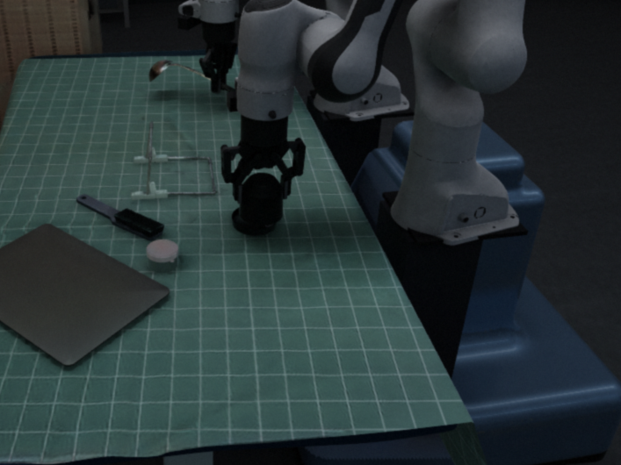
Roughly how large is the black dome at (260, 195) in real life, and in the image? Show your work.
Real size: about 8.9 cm
Opposite edges: (260, 173), (260, 225)
Size in pixels = 225 - 173 = 52 px
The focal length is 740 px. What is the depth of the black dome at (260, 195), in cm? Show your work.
Distance from the camera = focal length * real size / size in pixels = 740 * 8.9 / 52 = 126.7 cm
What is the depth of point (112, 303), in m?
1.12
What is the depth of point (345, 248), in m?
1.26
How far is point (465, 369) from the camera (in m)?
1.62
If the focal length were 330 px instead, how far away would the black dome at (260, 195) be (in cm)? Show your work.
Distance from the camera = focal length * real size / size in pixels = 330 * 8.9 / 52 = 56.5 cm
